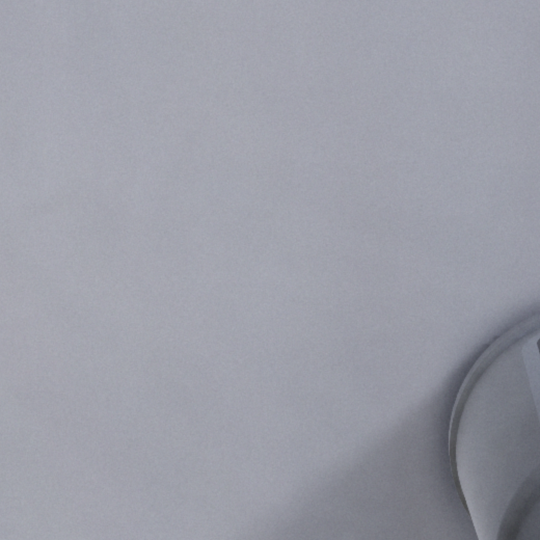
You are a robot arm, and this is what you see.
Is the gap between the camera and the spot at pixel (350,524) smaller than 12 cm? No
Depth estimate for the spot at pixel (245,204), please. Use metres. It's roughly 0.235 m from the lens.
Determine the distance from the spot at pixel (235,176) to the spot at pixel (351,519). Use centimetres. They're about 5.9 cm apart.
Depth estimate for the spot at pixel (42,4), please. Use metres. The camera is 0.231 m from the spot at pixel (42,4).
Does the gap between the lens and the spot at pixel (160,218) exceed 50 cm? No
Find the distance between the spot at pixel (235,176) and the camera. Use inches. I'd estimate 9.2 in.
